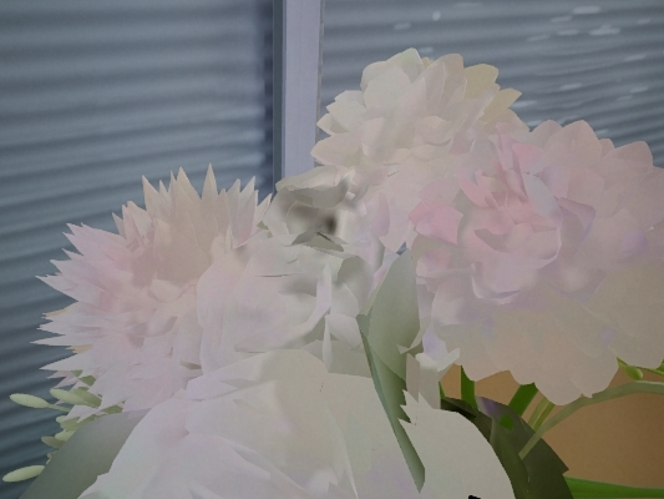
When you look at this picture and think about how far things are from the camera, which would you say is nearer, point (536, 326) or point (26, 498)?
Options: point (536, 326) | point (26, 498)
point (536, 326)
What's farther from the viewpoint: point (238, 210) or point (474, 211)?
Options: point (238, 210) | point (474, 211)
point (238, 210)
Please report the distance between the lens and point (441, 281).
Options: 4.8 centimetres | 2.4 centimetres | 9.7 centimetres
9.7 centimetres
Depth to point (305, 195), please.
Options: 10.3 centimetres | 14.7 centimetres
10.3 centimetres
